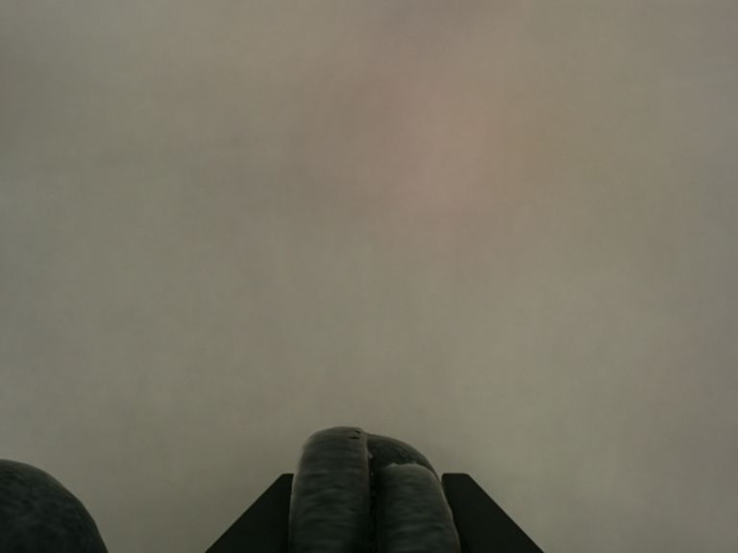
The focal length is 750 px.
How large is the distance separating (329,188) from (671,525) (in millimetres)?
195

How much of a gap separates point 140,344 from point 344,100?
144mm

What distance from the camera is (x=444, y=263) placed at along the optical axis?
0.323m

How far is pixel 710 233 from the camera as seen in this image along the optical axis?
0.327 meters

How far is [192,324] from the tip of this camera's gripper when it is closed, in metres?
0.210

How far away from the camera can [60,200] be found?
334 mm

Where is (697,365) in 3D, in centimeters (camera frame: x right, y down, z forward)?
(13.4, 3.6, 30.7)

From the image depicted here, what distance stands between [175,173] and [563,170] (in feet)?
0.575

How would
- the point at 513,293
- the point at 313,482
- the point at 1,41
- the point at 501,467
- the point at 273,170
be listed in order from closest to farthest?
the point at 313,482, the point at 501,467, the point at 513,293, the point at 273,170, the point at 1,41

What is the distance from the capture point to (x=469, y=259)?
0.324 m

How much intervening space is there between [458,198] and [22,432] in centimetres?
20.6

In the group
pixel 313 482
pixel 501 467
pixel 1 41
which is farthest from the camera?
pixel 1 41

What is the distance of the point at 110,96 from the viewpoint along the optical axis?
353 mm

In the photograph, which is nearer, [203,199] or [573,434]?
[573,434]

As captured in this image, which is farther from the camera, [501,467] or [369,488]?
[501,467]

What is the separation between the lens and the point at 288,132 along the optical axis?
34.6 cm

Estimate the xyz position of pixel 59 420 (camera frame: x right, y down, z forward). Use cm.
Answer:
(-12.4, 5.8, 30.1)

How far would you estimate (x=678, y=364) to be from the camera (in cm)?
30.7

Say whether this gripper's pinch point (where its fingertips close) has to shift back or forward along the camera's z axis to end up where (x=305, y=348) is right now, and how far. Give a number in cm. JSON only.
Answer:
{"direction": "forward", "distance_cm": 19.1}

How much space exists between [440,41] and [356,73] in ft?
0.146

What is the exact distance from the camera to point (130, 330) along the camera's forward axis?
31.3 cm

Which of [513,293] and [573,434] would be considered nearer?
[573,434]

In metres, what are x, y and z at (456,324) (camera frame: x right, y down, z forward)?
(0.037, 0.020, 0.314)

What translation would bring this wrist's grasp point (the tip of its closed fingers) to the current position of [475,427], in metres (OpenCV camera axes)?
(0.042, 0.023, 0.180)

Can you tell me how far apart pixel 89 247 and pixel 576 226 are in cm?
21.2

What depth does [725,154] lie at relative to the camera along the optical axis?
1.118ft

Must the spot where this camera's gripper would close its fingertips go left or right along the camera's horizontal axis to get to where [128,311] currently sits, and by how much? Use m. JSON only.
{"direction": "left", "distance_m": 0.102}
